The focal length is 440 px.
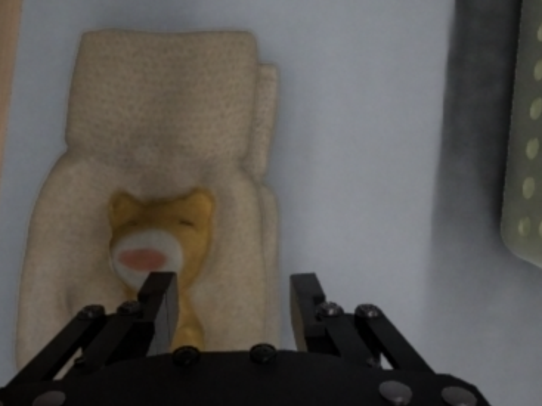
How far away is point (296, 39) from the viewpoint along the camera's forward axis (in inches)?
7.70

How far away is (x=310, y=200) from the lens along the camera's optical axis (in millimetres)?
195

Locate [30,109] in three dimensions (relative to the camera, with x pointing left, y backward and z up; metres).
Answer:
(0.113, -0.200, 0.044)

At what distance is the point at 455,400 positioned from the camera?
74mm

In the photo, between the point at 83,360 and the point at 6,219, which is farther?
the point at 6,219

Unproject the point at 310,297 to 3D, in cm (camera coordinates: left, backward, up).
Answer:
(-1.1, -12.5, -2.7)

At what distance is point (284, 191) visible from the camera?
0.642 ft

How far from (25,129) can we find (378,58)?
16.4 cm

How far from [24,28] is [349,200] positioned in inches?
6.70

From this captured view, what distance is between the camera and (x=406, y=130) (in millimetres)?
194

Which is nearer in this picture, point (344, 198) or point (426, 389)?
point (426, 389)

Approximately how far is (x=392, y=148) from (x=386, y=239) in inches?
1.56

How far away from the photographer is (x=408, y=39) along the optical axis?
0.194m

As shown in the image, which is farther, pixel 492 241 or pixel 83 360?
pixel 492 241

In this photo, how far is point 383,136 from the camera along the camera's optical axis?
0.194 m

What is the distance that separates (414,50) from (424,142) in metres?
0.040

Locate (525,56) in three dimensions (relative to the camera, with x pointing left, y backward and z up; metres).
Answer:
(-0.101, -0.182, 0.058)

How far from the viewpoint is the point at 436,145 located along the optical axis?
7.60 inches

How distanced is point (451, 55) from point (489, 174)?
0.175ft

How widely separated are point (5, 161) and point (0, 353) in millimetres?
91

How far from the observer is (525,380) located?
191 millimetres
